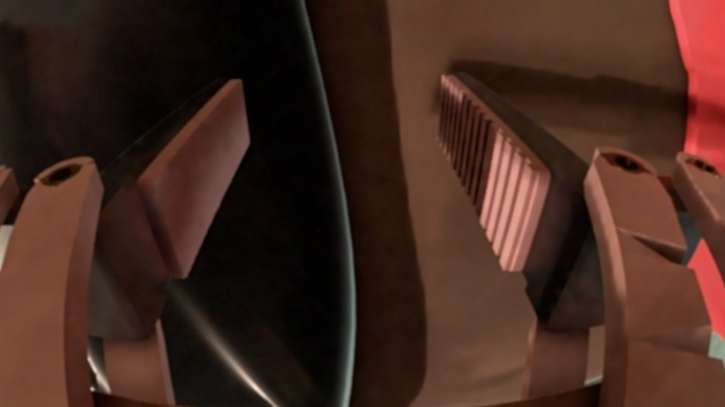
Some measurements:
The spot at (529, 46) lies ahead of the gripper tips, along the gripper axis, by 4 centimeters.
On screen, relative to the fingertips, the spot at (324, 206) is lower.
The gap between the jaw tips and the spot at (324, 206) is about 4 centimeters.
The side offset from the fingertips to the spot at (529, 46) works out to 7 centimeters to the right.
